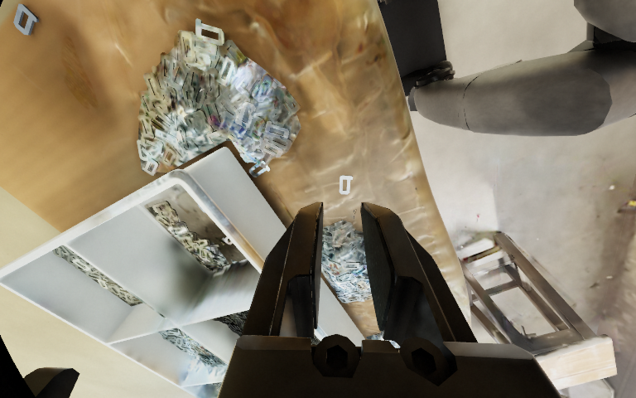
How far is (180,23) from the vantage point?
0.09 meters

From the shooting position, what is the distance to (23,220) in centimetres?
16.5

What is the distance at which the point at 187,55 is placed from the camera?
9.8 centimetres

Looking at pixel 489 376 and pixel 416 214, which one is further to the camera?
pixel 416 214

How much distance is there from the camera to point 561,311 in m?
0.85

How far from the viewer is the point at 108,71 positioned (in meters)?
0.11

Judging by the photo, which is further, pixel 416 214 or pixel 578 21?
pixel 578 21

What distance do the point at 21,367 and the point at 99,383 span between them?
0.380 ft

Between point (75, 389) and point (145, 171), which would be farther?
point (75, 389)

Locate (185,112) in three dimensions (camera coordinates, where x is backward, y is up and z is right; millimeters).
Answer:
(-104, 40, -62)

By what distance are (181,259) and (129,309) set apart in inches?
3.10

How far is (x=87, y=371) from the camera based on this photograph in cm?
31.8

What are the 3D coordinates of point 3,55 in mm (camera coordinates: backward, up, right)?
(-106, 68, -149)

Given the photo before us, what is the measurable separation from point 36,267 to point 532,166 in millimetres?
1448

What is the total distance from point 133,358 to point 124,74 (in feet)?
0.66

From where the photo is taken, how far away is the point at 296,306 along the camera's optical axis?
6.0 cm

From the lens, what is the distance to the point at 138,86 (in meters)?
0.11

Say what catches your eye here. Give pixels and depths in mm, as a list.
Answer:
- white compartment tray [110, 320]: 170 mm
- wooden stool [582, 348]: 762 mm
